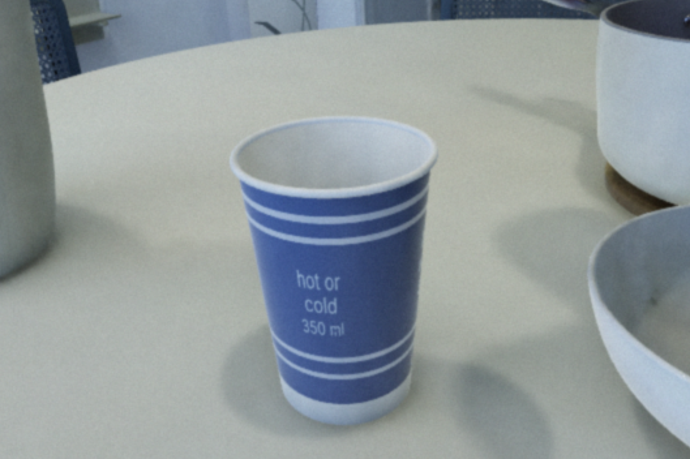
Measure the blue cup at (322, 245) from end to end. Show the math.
Physical span: about 13.3 cm
Edge pixels: (302, 414), (338, 116)
Span in the image = sqrt((338 - 302)^2 + (414 - 116)^2) = 300 px
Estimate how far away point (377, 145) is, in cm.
34.1
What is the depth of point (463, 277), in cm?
42.1
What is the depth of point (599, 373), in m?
0.33
